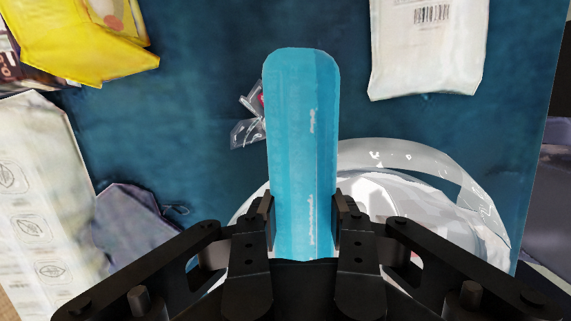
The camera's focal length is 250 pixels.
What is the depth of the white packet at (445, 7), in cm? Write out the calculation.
True span ≈ 12.1 cm
Edge pixels: (369, 7), (488, 7)
Apparent span = 488 - 369 = 119 px
Depth = focal length * true span / apparent span = 250 * 12.1 / 119 = 25.4 cm
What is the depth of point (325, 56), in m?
0.119
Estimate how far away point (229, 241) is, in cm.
10.8
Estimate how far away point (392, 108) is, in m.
0.299
